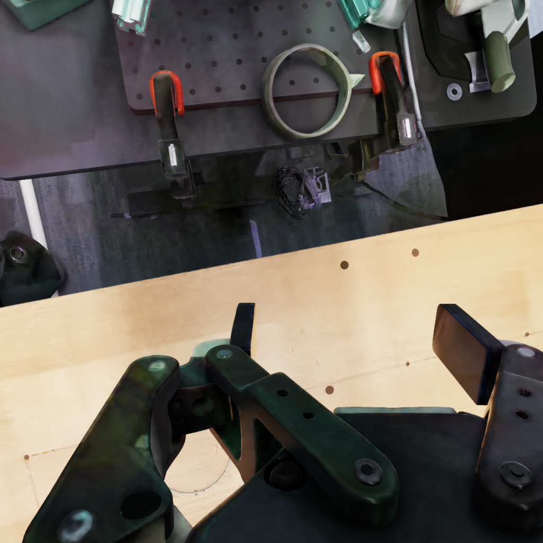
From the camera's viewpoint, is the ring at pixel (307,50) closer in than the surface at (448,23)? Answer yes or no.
Yes

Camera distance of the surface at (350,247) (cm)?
Its depth is about 40.3 cm.

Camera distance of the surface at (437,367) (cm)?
Its depth is about 42.1 cm.

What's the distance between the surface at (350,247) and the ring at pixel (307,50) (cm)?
I'd say 19.7 cm.

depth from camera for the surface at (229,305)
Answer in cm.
38.6 cm, roughly.

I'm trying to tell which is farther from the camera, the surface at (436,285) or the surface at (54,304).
The surface at (436,285) is further away.

